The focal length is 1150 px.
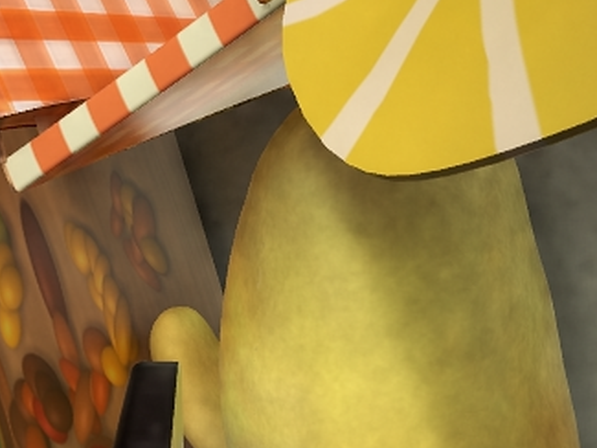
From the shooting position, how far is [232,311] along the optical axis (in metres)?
0.200

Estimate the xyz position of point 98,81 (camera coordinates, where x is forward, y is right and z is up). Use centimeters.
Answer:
(17.5, -3.0, 2.2)

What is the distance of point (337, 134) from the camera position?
4.84 inches

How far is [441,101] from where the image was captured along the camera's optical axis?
115 mm

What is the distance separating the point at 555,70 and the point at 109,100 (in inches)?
2.53

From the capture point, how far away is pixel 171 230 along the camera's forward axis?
24.6 centimetres

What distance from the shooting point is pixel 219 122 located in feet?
0.848

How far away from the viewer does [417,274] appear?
18.3 cm

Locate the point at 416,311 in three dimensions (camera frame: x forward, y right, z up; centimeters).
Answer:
(18.3, 1.8, -1.4)

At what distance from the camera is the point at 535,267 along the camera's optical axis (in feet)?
0.648

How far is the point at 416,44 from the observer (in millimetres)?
120

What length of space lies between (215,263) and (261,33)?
0.371 ft

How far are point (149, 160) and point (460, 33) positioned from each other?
140 mm

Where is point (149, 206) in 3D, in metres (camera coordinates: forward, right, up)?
(0.241, -0.031, 0.004)

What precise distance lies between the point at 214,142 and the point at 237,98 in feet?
0.178

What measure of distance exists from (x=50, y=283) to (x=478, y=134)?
11.2 centimetres

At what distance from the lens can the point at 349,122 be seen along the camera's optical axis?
122mm

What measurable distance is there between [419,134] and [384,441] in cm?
7.7
